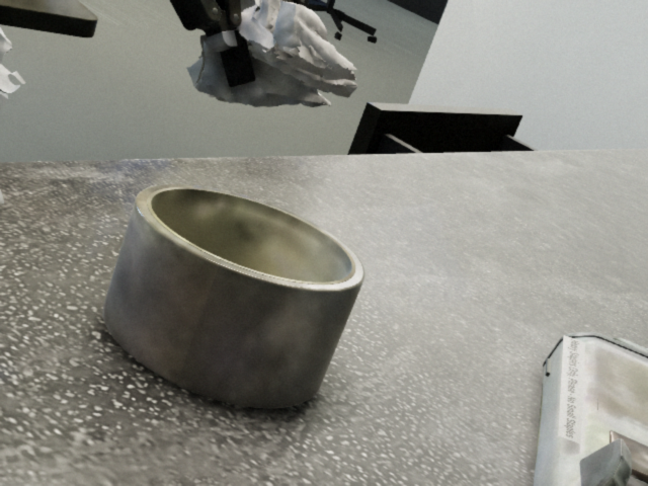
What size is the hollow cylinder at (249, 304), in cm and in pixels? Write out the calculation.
Real size ~ 8.4 cm
Edge pixels: (119, 252), (338, 340)
Size in the image = sqrt((338 - 119)**2 + (340 - 252)**2) = 236 px
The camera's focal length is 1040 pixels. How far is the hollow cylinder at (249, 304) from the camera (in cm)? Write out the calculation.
Depth = focal length * real size / size in the image = 1040 * 8.4 / 236 = 37.0 cm
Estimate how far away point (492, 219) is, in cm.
68.1
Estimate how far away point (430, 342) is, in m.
0.47
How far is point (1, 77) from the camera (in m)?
0.46
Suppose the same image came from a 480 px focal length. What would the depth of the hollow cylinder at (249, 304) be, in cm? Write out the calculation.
Depth = focal length * real size / size in the image = 480 * 8.4 / 236 = 17.1 cm
